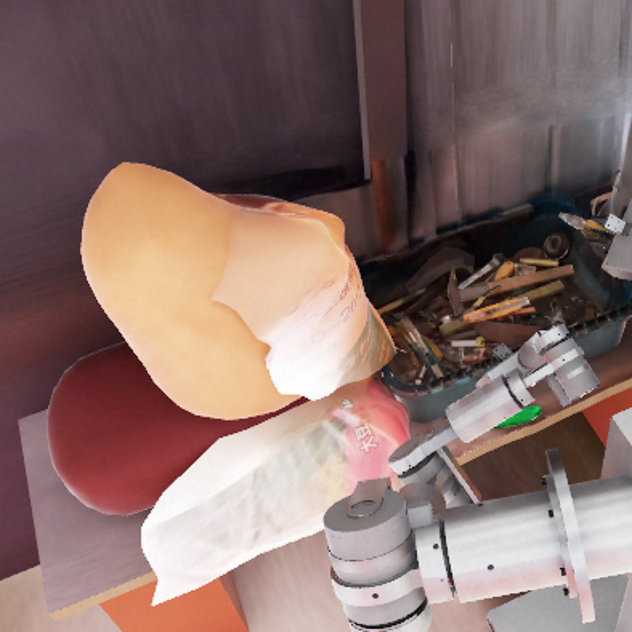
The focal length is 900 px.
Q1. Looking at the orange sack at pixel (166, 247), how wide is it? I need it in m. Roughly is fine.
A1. 0.4 m

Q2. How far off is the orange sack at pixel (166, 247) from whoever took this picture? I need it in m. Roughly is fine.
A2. 1.4 m

